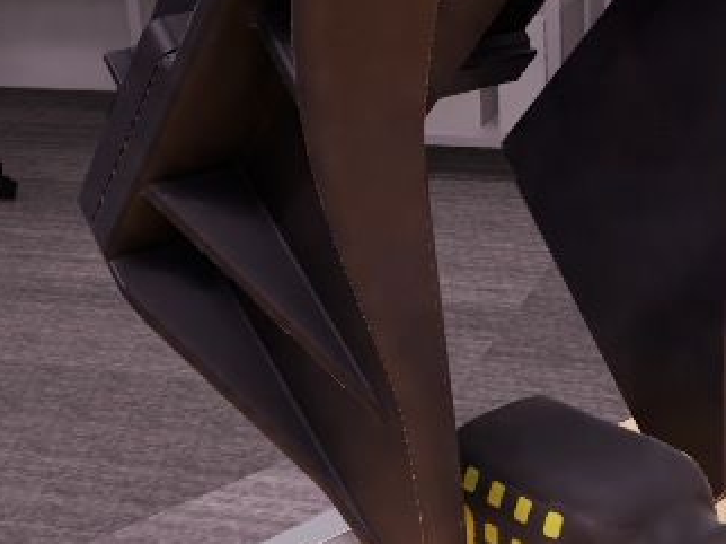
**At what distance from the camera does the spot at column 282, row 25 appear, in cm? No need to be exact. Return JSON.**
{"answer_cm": 19}

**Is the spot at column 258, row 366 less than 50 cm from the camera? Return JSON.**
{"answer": true}

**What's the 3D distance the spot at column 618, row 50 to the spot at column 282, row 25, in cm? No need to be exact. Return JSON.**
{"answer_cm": 8}

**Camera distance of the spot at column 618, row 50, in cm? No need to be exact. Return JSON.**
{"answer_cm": 25}

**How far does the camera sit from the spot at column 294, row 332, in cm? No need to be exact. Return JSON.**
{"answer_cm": 22}

